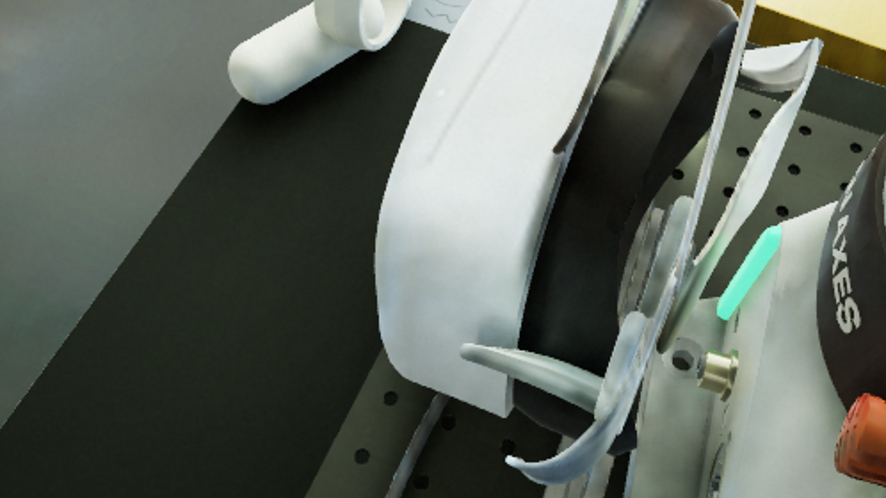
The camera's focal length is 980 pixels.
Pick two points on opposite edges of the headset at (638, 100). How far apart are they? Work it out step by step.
Physical size ≈ 13.8 cm
Opposite edges: (462, 12), (773, 168)
Size in the image = sqrt((773 - 462)^2 + (168 - 12)^2) = 348 px
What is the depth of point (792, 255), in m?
0.302
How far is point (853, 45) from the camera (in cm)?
53.8
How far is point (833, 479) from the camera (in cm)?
25.8
